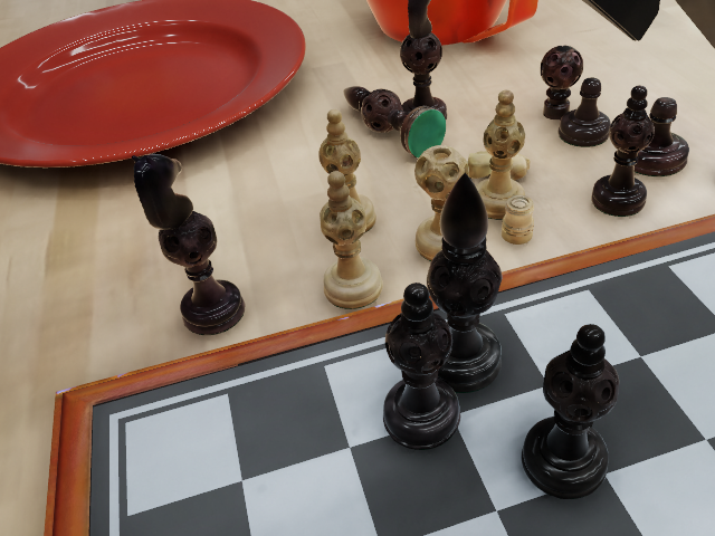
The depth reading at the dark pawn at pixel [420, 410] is twenty-three centimetres.
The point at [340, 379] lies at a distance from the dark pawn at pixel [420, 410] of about four centimetres.
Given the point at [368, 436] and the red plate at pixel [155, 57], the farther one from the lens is the red plate at pixel [155, 57].
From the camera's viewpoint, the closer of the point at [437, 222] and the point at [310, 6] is the point at [437, 222].
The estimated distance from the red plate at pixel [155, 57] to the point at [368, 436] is forty-two centimetres.
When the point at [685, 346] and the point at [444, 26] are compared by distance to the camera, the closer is the point at [685, 346].
